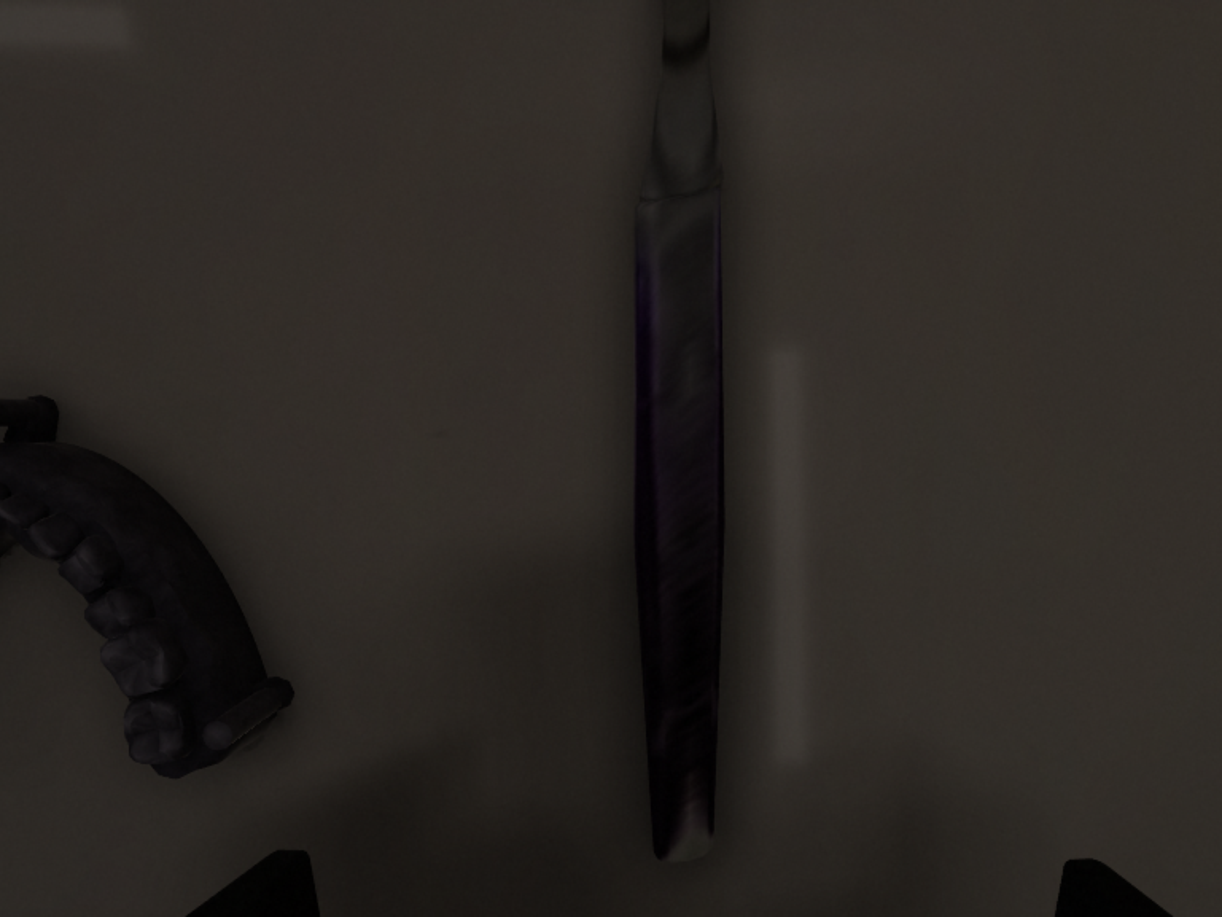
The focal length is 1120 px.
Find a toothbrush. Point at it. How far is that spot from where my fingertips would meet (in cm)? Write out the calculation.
Where the fingertips would meet: at (683, 905), depth ≈ 10.4 cm
Toothbrush: at (681, 680), depth ≈ 18.6 cm
Forward = object depth - fingertip depth = 18.6 - 10.4 = 8.2 cm
Right of the fingertips ≈ 0.1 cm
Down from the fingertips ≈ -0.5 cm
Straight-line distance = √(forward² + right² + down²) = √(8.2² + 0.1² + (-0.5)²) = 8.2 cm
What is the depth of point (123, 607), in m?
0.171
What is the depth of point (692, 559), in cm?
18.4
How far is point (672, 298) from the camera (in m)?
0.182
